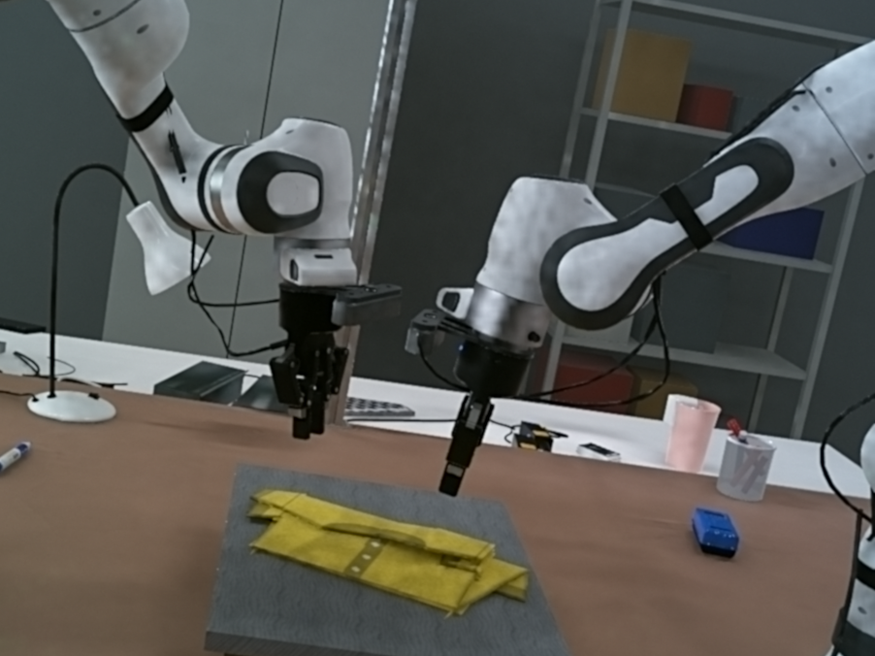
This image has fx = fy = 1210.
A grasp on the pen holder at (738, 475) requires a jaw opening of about 0.08 metres.
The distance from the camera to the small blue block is 1.82 metres.
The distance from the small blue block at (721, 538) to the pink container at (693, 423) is 0.72 metres.
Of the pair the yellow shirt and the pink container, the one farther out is the pink container.
